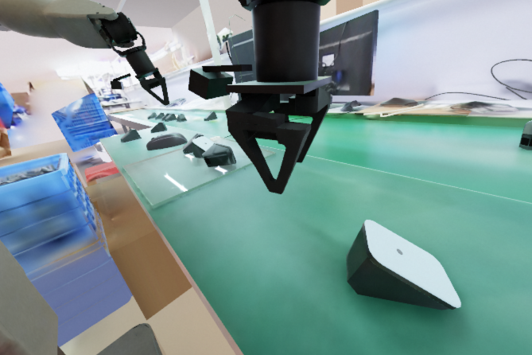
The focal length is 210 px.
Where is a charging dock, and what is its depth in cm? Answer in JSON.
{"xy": [227, 156], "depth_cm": 42.6}
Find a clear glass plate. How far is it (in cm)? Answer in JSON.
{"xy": [193, 174], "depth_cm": 41.9}
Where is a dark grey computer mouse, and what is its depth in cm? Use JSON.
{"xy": [179, 140], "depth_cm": 68.2}
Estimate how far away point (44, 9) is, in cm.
52.7
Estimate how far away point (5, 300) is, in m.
0.300
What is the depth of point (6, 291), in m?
0.310
